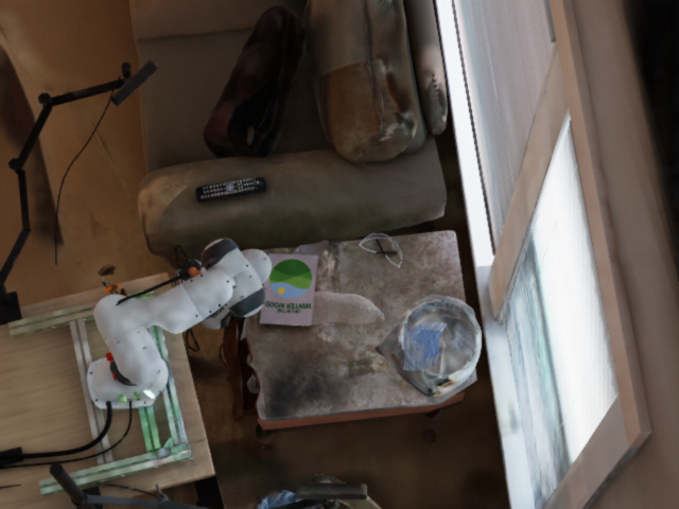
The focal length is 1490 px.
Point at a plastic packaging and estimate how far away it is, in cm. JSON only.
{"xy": [417, 347], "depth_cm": 410.8}
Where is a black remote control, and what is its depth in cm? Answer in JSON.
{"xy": [202, 192], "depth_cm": 440.0}
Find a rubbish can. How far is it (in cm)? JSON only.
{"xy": [454, 311], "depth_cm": 419.2}
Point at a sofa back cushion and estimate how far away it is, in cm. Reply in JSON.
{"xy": [352, 56], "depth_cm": 446.1}
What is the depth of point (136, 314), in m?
3.815
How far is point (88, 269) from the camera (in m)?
5.076
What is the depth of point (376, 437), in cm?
487.2
